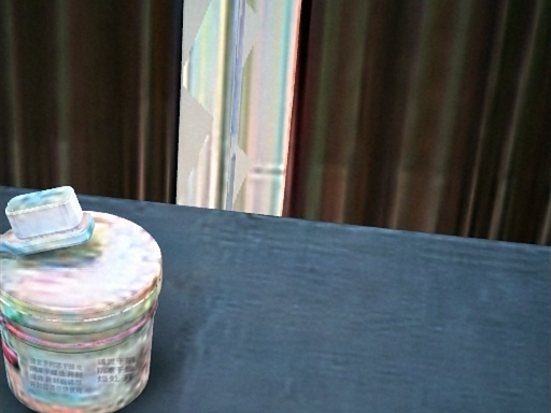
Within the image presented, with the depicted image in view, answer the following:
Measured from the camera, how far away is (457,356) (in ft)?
1.610

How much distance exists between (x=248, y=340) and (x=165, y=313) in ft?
0.104

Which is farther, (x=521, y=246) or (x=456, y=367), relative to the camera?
(x=521, y=246)

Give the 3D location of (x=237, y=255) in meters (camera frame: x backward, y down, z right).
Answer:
(-0.533, 0.018, -0.014)

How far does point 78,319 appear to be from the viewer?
1.402 feet

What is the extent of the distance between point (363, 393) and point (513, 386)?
51 millimetres

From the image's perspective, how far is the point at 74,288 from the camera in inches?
17.07

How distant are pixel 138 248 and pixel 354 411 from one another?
0.087 meters

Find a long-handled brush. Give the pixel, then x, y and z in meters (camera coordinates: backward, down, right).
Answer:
[65, 226], at (-0.433, 0.006, -0.063)

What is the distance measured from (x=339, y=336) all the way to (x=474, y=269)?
0.218ft

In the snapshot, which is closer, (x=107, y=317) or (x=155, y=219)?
(x=107, y=317)

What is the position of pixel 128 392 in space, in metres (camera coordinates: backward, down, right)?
(-0.457, 0.059, -0.046)

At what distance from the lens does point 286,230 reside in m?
0.548

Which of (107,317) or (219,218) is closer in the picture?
(107,317)

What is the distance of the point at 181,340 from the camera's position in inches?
19.31

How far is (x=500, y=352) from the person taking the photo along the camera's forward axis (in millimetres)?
494

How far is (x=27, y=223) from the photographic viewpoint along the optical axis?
0.433m

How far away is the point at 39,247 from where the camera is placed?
0.436 meters
